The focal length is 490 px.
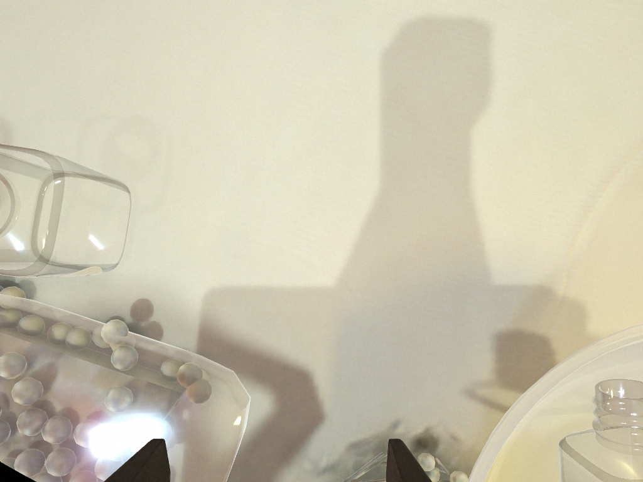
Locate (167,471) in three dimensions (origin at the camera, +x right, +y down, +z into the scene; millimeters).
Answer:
(-39, 58, 123)

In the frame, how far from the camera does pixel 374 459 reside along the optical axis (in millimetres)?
143

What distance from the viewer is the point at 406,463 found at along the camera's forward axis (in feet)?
0.35

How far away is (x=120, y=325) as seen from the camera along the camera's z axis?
13.5cm

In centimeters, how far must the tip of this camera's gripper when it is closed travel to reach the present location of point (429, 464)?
4.6

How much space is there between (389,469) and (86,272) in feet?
0.30

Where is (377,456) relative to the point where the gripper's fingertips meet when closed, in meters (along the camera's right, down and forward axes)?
(0.027, 0.009, 0.020)

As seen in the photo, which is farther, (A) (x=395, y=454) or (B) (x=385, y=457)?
(B) (x=385, y=457)

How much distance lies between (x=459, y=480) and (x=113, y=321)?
0.11m

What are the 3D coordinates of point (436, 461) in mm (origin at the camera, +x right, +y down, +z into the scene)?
(34, 65, 143)

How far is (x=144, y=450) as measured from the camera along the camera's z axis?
113 millimetres

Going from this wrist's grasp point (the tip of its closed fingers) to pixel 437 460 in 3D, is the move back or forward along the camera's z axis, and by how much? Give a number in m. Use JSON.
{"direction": "forward", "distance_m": 0.020}

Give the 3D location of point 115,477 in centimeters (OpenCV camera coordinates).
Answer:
(-4.3, 4.9, 10.1)

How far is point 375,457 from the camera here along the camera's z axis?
144 mm

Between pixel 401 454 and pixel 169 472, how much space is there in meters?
0.06

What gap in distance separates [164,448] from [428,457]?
7.3cm

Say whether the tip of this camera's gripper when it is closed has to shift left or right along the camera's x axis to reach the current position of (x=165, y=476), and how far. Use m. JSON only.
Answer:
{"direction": "left", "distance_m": 0.028}

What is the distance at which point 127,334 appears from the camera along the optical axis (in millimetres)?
136

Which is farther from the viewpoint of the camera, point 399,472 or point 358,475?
point 358,475

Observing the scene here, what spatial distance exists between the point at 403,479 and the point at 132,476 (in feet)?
0.18

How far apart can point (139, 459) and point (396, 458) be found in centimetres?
5.7

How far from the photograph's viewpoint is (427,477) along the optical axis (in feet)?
0.33

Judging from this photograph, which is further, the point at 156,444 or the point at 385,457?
the point at 385,457

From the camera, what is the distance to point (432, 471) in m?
0.14

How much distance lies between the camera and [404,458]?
0.11 metres
